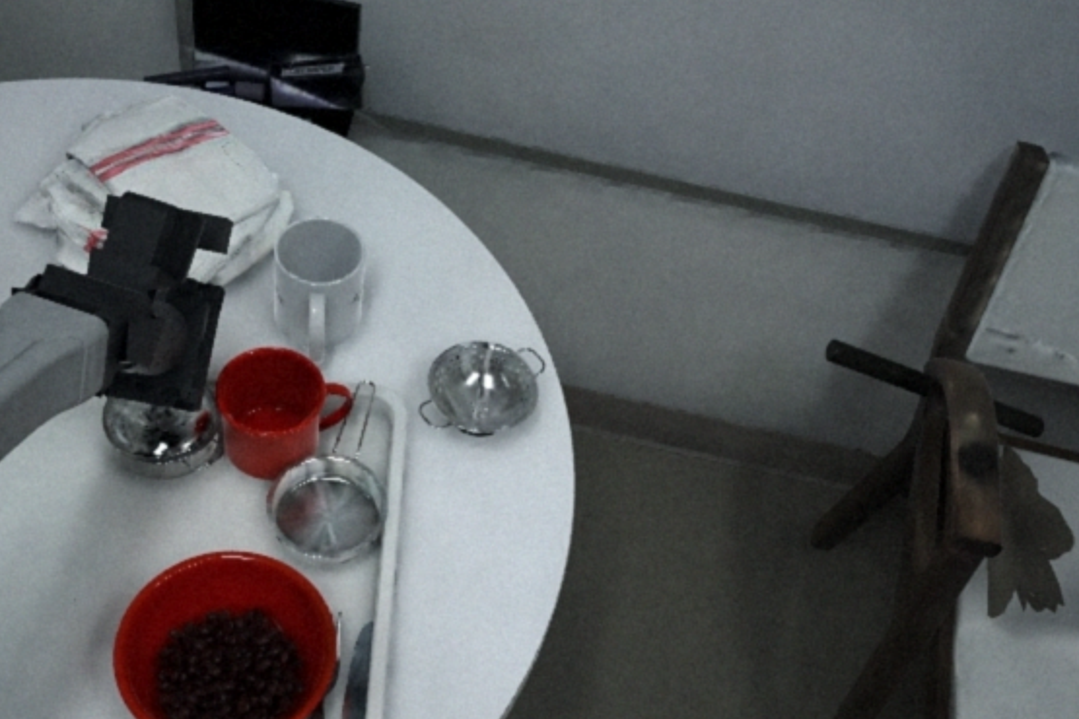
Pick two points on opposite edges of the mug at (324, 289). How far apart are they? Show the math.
Physical size ≈ 7.9 cm
Opposite edges: (274, 289), (363, 289)
Size in the image = 363 − 274 = 89 px
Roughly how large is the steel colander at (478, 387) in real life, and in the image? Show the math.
Physical size ≈ 10.0 cm
Opposite edges: (428, 378), (538, 399)
Size in the image = √((538 − 428)² + (399 − 378)²) = 112 px
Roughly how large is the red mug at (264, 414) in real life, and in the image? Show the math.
Physical size ≈ 11.1 cm
Opposite edges: (228, 458), (311, 361)
Size in the image = √((311 − 228)² + (458 − 361)²) = 128 px
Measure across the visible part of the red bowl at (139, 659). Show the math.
Physical size ≈ 16.2 cm
Opposite edges: (113, 651), (335, 651)
Size in the image = 335 − 113 = 222 px
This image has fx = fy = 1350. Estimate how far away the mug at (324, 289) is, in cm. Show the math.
Distance = focal length × physical size ÷ size in the image = 1350 × 7.9 ÷ 89 = 119.8 cm
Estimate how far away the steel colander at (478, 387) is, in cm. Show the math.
Distance = focal length × physical size ÷ size in the image = 1350 × 10.0 ÷ 112 = 120.5 cm
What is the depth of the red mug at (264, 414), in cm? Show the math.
Distance = focal length × physical size ÷ size in the image = 1350 × 11.1 ÷ 128 = 117.1 cm
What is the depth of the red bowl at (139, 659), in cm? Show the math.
Distance = focal length × physical size ÷ size in the image = 1350 × 16.2 ÷ 222 = 98.5 cm
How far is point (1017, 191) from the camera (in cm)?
152.7
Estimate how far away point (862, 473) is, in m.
2.102
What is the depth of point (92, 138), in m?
1.280
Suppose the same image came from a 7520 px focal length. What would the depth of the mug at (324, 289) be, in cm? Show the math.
Distance = focal length × physical size ÷ size in the image = 7520 × 7.9 ÷ 89 = 667.5 cm
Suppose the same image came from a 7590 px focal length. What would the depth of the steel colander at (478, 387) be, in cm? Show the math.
Distance = focal length × physical size ÷ size in the image = 7590 × 10.0 ÷ 112 = 677.7 cm
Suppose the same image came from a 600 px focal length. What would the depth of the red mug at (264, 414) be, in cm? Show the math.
Distance = focal length × physical size ÷ size in the image = 600 × 11.1 ÷ 128 = 52.0 cm
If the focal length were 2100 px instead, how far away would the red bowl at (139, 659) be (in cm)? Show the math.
Distance = focal length × physical size ÷ size in the image = 2100 × 16.2 ÷ 222 = 153.2 cm
